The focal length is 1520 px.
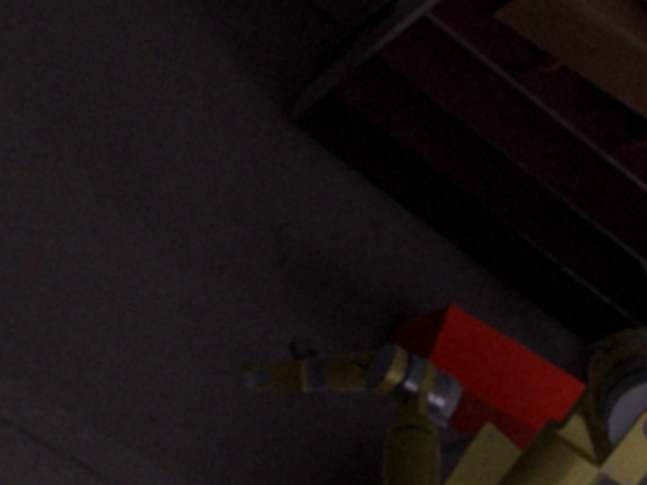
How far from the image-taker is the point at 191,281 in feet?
8.196

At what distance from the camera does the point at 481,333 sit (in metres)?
2.473

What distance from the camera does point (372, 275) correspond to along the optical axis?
2.645 meters

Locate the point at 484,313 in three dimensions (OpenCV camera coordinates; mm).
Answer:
(288, 128, 2723)

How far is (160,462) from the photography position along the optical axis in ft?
7.867

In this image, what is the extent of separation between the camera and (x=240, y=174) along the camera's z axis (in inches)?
101.81

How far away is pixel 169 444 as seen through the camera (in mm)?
2412

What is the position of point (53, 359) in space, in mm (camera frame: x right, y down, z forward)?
(-419, 181, 2367)

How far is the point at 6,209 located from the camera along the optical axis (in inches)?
94.34

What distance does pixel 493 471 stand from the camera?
2.320 meters

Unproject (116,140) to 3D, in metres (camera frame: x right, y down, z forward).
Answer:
(-0.339, -0.168, 2.506)

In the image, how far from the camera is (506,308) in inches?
108.10

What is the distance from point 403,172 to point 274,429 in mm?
528

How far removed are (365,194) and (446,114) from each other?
216 millimetres

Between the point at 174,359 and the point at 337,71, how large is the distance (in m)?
0.535
